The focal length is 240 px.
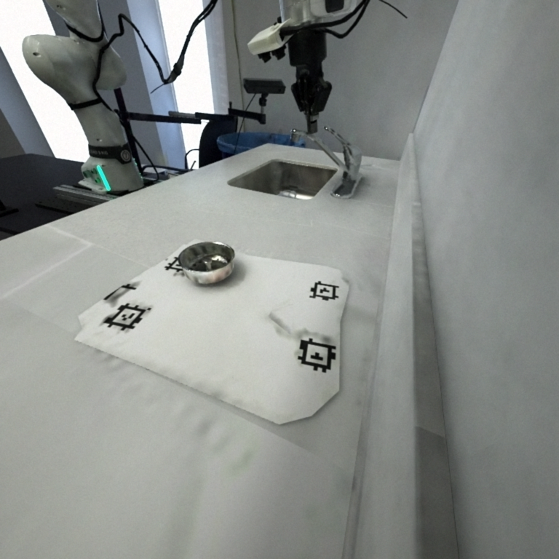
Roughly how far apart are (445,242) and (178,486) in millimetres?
277

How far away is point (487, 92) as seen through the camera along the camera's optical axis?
8.10 inches

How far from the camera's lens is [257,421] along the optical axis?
20.8cm

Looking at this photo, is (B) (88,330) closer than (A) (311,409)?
No

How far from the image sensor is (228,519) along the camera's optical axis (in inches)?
6.33

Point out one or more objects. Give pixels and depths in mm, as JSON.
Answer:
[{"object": "chrome faucet fixture", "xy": [341, 186], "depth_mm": 667}, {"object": "white paper sheet", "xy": [279, 352], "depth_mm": 260}, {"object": "chrome tap lever handle", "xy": [356, 153], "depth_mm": 655}]

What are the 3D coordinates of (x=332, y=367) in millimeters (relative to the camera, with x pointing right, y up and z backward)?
(56, -91, -249)

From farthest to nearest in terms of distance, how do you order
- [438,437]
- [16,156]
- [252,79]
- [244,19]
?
[244,19], [16,156], [252,79], [438,437]

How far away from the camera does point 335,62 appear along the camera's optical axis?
1.26 metres

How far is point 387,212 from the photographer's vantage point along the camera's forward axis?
580mm

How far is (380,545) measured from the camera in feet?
0.38

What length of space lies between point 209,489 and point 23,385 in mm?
202

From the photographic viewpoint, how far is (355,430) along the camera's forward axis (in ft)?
0.68

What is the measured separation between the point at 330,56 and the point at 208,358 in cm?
168.0

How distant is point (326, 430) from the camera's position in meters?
0.20

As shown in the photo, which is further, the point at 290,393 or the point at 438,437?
the point at 290,393

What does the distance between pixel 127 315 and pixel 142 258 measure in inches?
5.12

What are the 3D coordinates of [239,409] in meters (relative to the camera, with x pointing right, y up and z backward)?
(-0.036, -0.117, -0.215)
